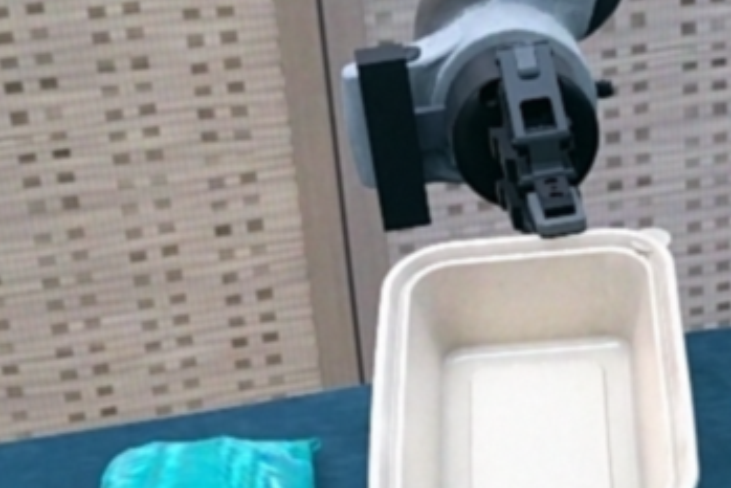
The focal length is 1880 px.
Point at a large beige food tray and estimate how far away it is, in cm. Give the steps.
Position in the image: (579, 436)
Opposite edges: (370, 418), (690, 393)
Size in pixels = √((690 - 370)² + (418 - 393)²) = 321 px
Real size ≈ 12.8 cm
Distance from the camera = focal length × real size / size in pixels = 1880 × 12.8 / 321 = 75.0 cm
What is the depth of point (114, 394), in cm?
136.6
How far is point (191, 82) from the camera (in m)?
1.291
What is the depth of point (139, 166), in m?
1.303
